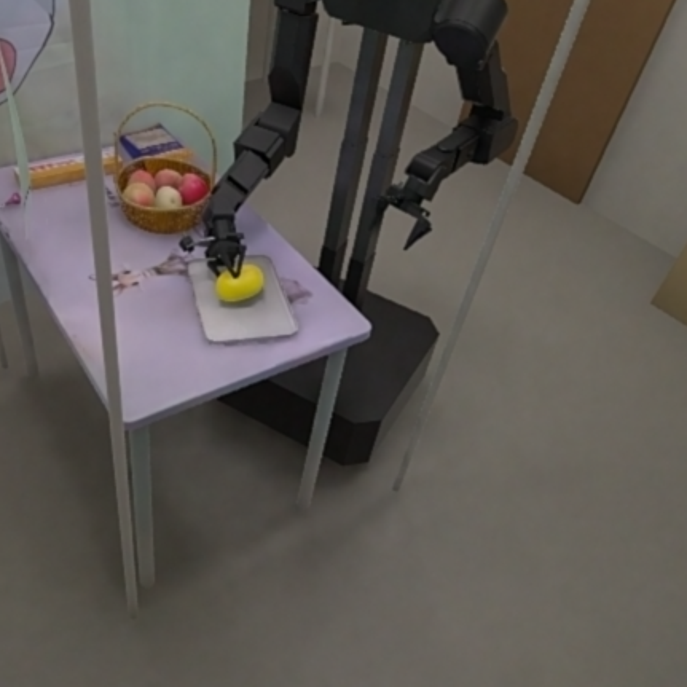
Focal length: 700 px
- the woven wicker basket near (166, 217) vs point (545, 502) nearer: The woven wicker basket near (166, 217)
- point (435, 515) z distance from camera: 2.19 m
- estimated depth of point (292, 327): 1.59 m
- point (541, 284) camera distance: 3.21 m
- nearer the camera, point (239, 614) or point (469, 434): Point (239, 614)
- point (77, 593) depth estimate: 1.79 m
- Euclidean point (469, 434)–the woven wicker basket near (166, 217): 1.30 m
